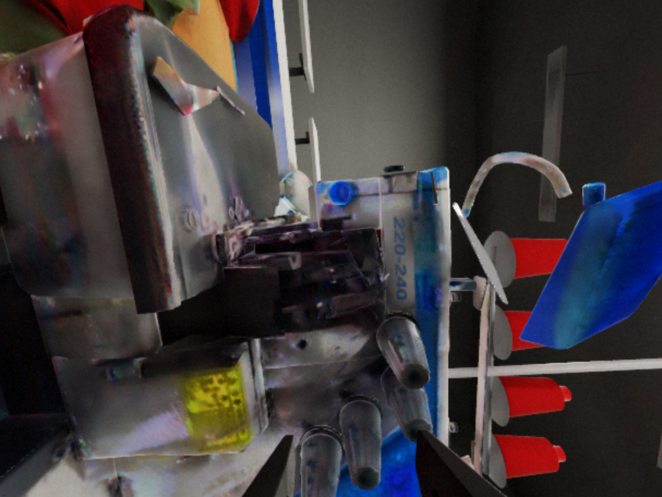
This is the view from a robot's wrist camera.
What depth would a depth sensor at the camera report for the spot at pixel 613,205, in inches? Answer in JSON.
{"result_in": 6}
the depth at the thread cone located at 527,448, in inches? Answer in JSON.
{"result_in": 21}
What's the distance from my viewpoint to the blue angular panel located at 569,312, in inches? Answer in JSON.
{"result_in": 7}
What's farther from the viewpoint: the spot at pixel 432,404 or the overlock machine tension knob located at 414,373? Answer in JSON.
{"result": "spot at pixel 432,404"}
